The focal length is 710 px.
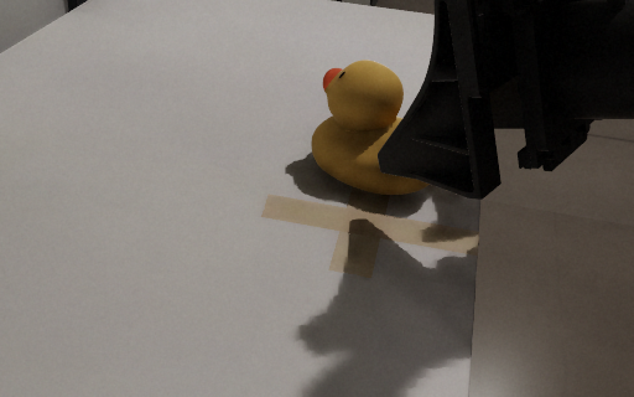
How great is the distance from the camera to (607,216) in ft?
6.057

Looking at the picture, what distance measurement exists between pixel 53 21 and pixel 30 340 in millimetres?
417

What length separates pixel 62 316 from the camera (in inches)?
13.09

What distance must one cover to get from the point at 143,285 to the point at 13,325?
6.2 centimetres

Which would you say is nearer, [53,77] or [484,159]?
[484,159]

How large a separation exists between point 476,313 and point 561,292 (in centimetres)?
22.4

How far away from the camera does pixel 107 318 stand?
33.4 cm

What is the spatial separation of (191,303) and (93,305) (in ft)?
0.152

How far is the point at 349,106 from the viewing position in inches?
16.81

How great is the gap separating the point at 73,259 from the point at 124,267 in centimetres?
2.7

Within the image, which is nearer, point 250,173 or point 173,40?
point 250,173

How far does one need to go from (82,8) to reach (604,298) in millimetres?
1296

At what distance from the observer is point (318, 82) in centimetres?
57.7

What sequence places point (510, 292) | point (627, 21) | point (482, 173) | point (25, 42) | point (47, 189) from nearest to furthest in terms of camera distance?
point (627, 21)
point (482, 173)
point (47, 189)
point (25, 42)
point (510, 292)

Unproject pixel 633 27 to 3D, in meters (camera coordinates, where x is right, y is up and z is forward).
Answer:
(0.137, 0.074, 0.308)

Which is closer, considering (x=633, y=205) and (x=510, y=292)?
(x=510, y=292)

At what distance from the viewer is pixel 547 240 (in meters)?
1.739

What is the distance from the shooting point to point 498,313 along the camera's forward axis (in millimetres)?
1501

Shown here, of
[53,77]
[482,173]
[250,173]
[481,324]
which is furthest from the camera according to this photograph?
[481,324]

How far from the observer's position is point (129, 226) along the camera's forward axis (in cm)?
39.5

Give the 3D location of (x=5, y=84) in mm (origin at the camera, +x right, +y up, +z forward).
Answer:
(-235, 85, 534)

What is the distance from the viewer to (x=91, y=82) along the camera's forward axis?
1.798 ft

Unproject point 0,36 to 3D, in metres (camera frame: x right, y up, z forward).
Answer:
(-0.267, 0.136, 0.599)
